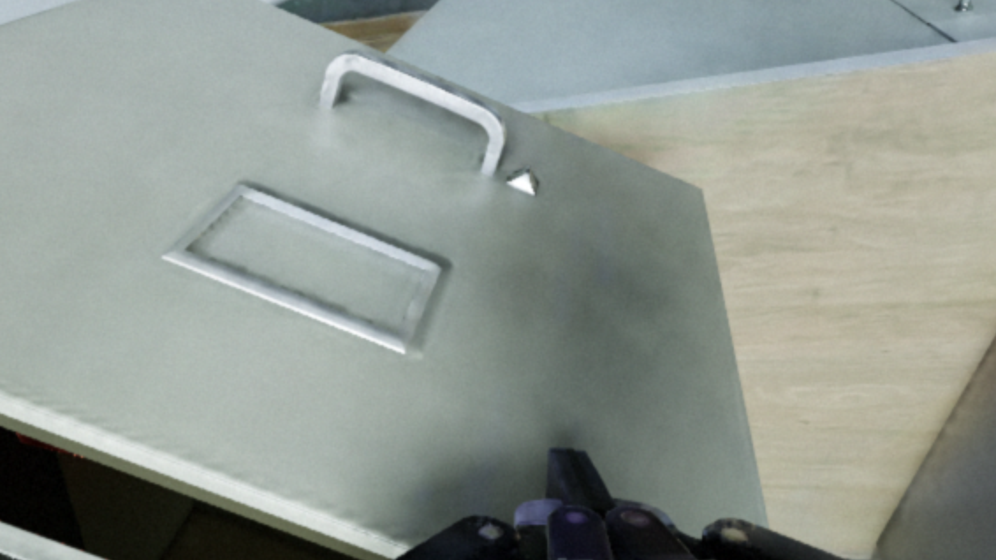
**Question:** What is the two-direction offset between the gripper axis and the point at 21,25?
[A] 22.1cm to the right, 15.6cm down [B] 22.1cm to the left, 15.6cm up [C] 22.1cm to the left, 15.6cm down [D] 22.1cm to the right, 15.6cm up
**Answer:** [B]

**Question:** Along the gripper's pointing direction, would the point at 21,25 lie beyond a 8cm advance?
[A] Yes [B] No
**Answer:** [A]

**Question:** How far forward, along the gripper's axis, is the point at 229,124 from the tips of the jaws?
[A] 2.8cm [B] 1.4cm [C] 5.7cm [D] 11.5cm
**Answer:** [D]

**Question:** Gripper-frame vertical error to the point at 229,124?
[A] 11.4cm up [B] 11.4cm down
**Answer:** [A]

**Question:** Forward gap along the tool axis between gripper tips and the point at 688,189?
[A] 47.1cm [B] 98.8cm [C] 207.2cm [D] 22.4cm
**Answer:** [D]

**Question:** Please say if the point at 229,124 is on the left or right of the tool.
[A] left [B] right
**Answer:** [A]

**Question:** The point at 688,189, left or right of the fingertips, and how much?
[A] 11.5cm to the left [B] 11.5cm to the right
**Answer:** [B]

